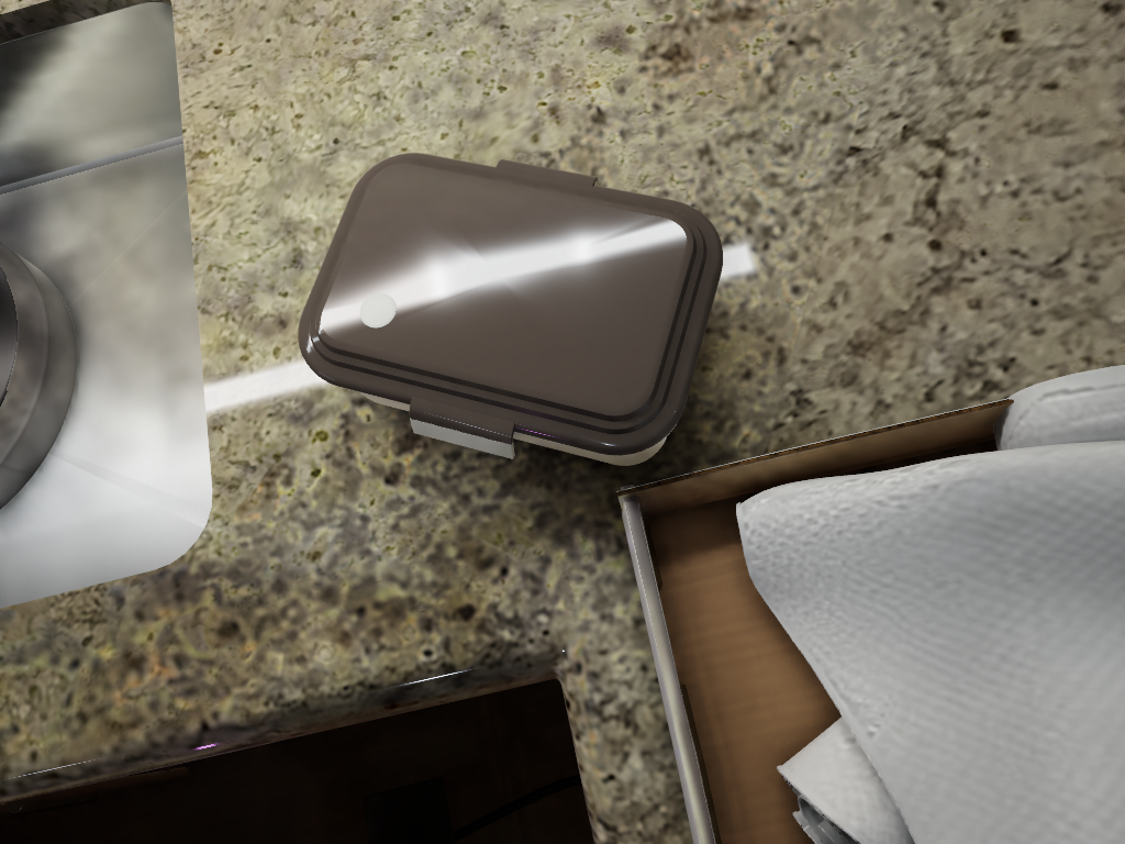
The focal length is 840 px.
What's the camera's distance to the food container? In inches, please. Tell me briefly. About 14.6 in.
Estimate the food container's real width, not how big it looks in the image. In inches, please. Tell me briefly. Just about 7.1 in.
